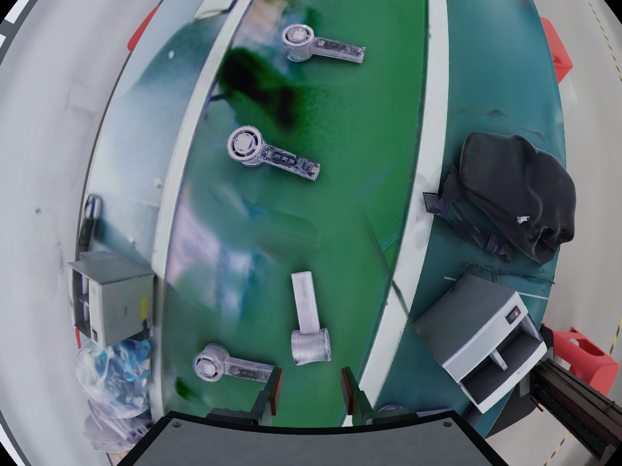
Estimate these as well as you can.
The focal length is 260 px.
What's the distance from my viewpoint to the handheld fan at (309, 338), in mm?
Approx. 368 millimetres

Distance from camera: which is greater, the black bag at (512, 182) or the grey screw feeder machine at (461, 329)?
The black bag

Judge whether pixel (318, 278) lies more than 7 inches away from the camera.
Yes

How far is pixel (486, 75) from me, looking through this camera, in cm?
Approx. 35.5 centimetres

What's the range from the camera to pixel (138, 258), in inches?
Approx. 17.9 inches

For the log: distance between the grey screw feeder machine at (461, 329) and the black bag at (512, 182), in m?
Approx. 0.230 metres

